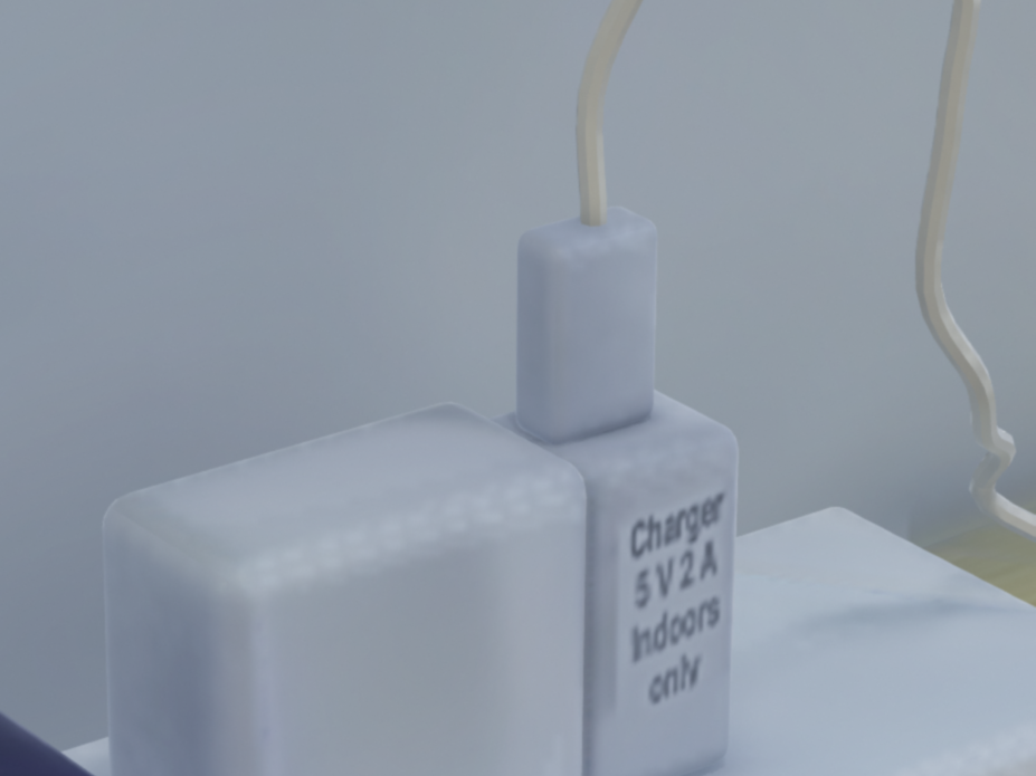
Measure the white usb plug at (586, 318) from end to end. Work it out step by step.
Real size ≈ 2.4 cm
Edge pixels: (585, 436), (587, 225)
Apparent size = √((587 − 585)² + (436 − 225)²) = 211 px
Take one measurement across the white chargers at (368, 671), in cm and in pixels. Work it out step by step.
Real size ≈ 5.3 cm
Edge pixels: (108, 747), (584, 610)
Apparent size = √((584 − 108)² + (747 − 610)²) = 495 px
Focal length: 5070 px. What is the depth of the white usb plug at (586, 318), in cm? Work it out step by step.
Distance from the camera = focal length × real size ÷ apparent size = 5070 × 2.4 ÷ 211 = 57.7 cm
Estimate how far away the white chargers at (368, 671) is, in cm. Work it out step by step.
Distance from the camera = focal length × real size ÷ apparent size = 5070 × 5.3 ÷ 495 = 54.3 cm
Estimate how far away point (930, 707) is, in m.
0.587
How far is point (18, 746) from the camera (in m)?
0.505
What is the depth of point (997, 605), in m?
0.611
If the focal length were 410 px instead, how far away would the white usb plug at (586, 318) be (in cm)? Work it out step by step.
Distance from the camera = focal length × real size ÷ apparent size = 410 × 2.4 ÷ 211 = 4.7 cm
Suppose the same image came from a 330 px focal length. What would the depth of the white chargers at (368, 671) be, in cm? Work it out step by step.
Distance from the camera = focal length × real size ÷ apparent size = 330 × 5.3 ÷ 495 = 3.5 cm
